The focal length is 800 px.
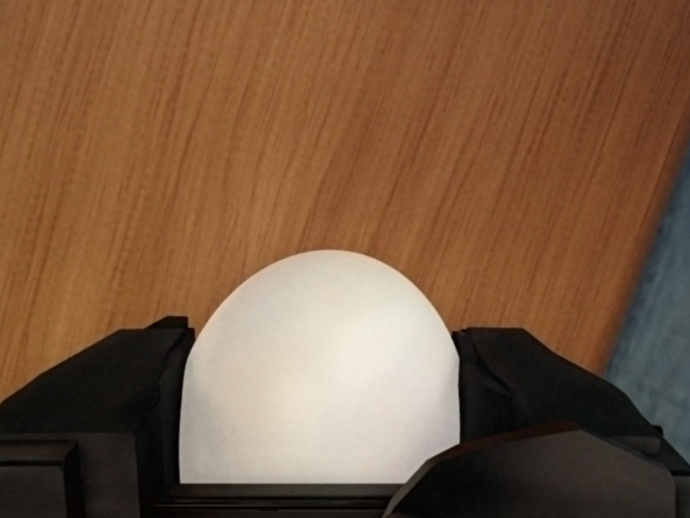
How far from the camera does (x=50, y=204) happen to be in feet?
0.53

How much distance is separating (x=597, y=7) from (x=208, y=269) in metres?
0.10

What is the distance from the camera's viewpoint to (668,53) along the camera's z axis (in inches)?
7.42

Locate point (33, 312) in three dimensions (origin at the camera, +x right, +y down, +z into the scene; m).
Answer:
(-0.065, 0.011, 0.165)

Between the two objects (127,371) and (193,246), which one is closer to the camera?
(127,371)

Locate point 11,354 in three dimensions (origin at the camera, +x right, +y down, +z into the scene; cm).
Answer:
(-7.0, 2.0, 16.6)

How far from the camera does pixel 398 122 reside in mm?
176

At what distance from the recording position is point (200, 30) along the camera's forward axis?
0.16 meters

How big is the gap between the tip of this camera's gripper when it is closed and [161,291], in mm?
56

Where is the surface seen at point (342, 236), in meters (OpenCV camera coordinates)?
(-0.001, -0.005, 0.178)

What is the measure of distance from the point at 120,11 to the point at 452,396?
0.337 feet

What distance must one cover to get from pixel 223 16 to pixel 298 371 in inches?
3.59

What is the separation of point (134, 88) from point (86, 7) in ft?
0.06

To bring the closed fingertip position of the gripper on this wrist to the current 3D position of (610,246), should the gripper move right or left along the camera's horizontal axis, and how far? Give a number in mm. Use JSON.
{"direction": "right", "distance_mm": 68}

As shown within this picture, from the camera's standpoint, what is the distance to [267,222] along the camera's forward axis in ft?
0.57

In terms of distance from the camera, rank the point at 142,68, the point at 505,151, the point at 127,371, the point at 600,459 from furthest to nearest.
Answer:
the point at 505,151
the point at 142,68
the point at 127,371
the point at 600,459

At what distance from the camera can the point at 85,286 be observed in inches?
6.57

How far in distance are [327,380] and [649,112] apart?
0.13 meters

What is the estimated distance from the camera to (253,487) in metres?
0.09

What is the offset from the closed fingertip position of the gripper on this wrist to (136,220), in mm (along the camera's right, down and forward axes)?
(-40, -29, 37)

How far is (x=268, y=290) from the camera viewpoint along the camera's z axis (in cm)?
10.9

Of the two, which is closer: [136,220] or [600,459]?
[600,459]

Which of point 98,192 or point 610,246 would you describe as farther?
point 610,246

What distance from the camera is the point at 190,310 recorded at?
17.3 centimetres

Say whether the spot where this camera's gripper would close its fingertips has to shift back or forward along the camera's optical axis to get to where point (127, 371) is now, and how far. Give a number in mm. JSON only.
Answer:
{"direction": "back", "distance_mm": 31}

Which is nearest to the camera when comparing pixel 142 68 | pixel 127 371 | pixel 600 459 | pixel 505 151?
pixel 600 459

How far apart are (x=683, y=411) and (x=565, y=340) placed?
0.03 metres
